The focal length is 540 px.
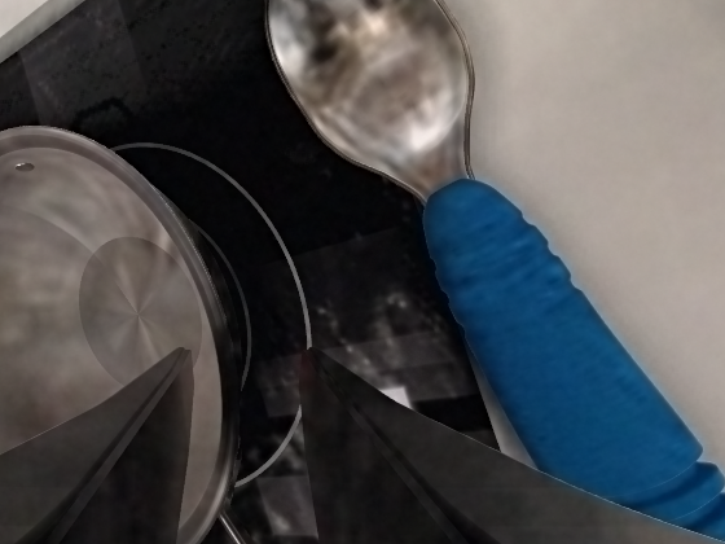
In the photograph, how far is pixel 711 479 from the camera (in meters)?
0.094

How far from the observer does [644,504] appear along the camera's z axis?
0.312 feet

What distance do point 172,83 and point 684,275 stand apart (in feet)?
0.339

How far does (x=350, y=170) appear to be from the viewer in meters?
0.108

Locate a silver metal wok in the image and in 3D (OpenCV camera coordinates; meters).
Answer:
(55, 308), at (-0.084, 0.010, 0.137)

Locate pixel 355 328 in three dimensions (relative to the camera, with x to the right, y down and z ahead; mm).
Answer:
(-3, 11, 116)

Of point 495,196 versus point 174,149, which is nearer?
point 495,196

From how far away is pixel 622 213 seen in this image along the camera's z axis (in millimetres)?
101

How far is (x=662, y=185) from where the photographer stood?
0.322ft

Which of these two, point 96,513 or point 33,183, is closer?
point 96,513

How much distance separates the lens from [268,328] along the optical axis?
0.122 metres

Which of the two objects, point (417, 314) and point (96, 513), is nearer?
point (96, 513)

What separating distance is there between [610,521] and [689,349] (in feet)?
0.231

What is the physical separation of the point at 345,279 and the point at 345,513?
0.051 m

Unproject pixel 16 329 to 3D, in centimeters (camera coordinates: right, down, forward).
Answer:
(-9.4, 1.6, 13.4)

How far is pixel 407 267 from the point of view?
0.359ft

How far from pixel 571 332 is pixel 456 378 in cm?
2.7

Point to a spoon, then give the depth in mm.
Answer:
(408,52), 97 mm

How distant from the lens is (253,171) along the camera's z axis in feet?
0.376
